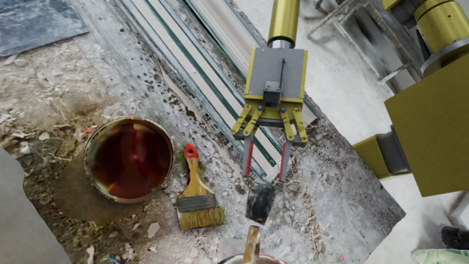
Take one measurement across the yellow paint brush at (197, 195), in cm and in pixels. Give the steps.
Actual size: about 20.6 cm
Edges: (191, 143), (202, 228)
Apparent size = sqrt((202 - 191)^2 + (228 - 143)^2) = 86 px
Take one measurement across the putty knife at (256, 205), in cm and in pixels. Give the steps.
Actual size: about 6.6 cm
Edges: (251, 219), (266, 183)
Apparent size = sqrt((266 - 251)^2 + (219 - 183)^2) = 39 px
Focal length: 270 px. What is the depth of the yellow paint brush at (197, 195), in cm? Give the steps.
Depth = focal length * actual size / apparent size = 270 * 20.6 / 86 = 64.7 cm
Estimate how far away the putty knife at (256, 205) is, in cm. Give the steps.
Depth = focal length * actual size / apparent size = 270 * 6.6 / 39 = 45.7 cm
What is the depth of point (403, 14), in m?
0.804
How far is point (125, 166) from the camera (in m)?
0.607
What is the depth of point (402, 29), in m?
1.802
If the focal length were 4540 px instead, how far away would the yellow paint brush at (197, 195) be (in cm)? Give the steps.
Depth = focal length * actual size / apparent size = 4540 * 20.6 / 86 = 1087.5 cm
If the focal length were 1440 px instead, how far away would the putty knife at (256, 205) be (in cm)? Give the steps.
Depth = focal length * actual size / apparent size = 1440 * 6.6 / 39 = 243.7 cm
